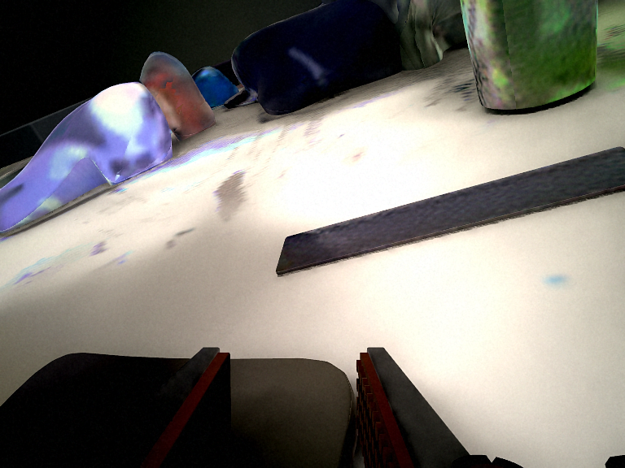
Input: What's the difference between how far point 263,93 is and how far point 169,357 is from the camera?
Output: 13.8 inches farther.
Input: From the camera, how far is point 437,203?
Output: Estimated at 7.6 inches.
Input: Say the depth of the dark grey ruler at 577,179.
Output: Close to 6.7 inches.
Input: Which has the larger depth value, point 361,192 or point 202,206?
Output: That's point 202,206.
